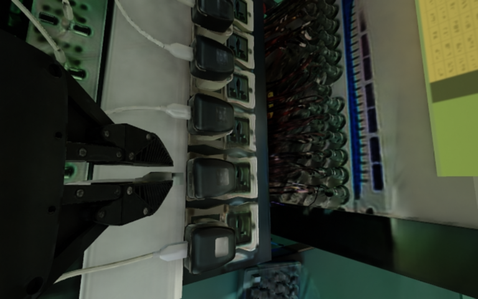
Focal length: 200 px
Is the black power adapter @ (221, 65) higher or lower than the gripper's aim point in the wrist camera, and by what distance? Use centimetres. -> 13.2 centimeters up in the tool frame.
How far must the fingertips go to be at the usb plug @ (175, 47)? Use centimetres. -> 14.1 centimeters from the fingertips.
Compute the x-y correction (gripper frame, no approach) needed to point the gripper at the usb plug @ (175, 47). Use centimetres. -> Go 0.4 centimeters to the right and 14.1 centimeters up.
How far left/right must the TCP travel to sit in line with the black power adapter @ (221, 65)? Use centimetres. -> Around 5.0 centimeters to the right.
